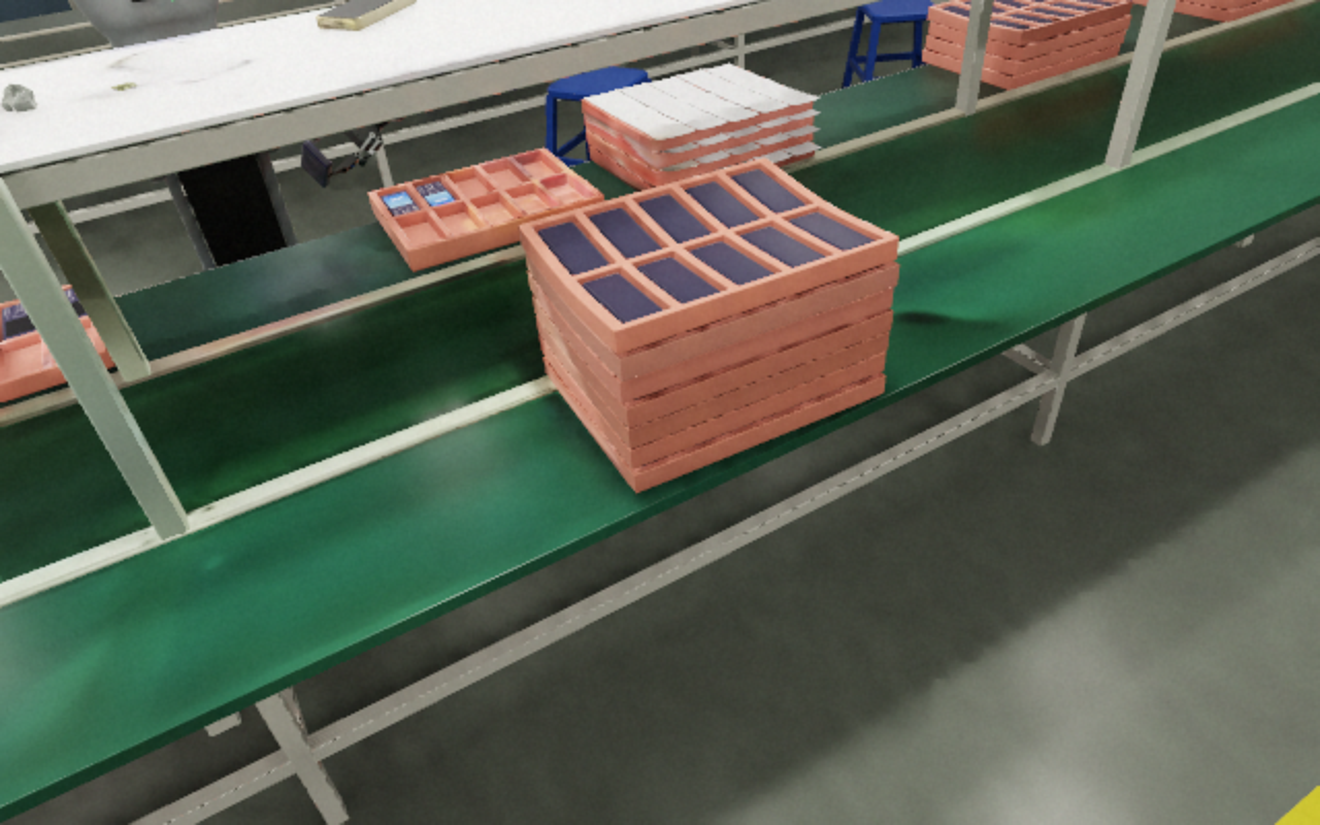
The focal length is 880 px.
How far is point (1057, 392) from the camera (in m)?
2.129
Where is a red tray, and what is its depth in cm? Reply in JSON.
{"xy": [537, 178], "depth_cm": 186.4}
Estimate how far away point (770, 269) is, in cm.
107.0
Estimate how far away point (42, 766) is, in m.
0.867
